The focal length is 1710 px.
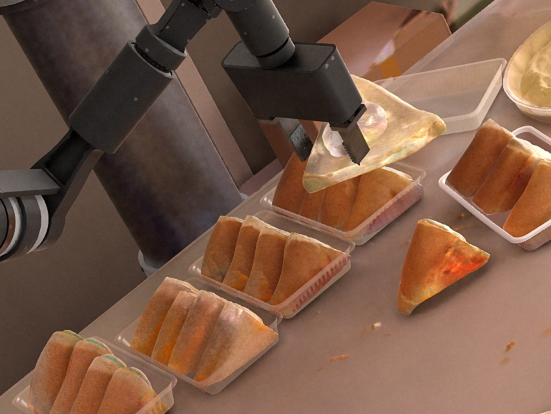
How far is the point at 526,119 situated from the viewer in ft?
6.805

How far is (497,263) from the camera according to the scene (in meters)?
1.841

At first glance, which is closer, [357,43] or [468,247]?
[468,247]

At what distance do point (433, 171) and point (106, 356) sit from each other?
0.462 metres

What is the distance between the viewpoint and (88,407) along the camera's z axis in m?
1.892

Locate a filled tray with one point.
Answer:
[128,333]

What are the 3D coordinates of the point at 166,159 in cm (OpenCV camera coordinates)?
(-14.3, -6.2, 223.5)

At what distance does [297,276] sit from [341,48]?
1.824 meters

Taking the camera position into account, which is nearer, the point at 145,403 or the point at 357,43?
the point at 145,403

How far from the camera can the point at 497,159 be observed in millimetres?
1938

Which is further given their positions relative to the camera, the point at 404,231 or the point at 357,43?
the point at 357,43

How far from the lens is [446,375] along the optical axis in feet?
5.628

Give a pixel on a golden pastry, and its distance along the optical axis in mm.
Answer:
(431, 270), 1810 mm

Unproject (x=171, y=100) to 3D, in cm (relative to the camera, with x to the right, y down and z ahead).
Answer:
(-13.6, -13.9, 223.1)

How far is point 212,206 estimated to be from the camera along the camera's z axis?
228.7cm

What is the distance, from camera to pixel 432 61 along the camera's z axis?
232.1cm

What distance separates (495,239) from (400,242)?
0.423 ft

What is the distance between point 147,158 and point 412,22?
1525 mm

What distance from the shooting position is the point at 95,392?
1.893 m
